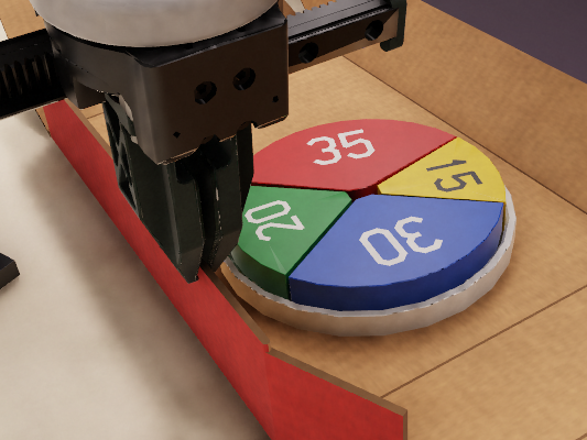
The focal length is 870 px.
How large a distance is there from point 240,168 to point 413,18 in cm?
22.4

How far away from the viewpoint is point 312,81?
1.459 ft

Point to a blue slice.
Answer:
[392, 245]

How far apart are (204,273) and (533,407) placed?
0.110 m

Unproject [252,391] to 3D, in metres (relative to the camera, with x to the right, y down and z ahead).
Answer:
(-0.013, 0.053, 0.269)

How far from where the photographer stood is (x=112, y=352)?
31.0cm

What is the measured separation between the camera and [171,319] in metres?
0.320

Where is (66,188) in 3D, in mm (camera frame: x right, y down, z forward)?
(-104, -14, 395)

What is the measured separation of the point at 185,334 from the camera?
313 mm

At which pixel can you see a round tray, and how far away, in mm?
[416,314], 296 mm

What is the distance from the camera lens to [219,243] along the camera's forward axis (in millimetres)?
256

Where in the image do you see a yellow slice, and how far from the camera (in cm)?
(464,175), 33.5 cm

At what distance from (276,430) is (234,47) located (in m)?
0.125

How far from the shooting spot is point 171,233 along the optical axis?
9.71 inches

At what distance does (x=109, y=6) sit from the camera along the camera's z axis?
0.178 m

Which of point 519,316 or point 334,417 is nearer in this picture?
point 334,417

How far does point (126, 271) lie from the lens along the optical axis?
345mm

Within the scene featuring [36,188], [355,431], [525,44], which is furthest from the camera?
[525,44]

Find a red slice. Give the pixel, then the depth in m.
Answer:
(313, 167), 0.349 m

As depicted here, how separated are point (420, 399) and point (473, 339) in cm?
3.2

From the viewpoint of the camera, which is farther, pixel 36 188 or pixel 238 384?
pixel 36 188
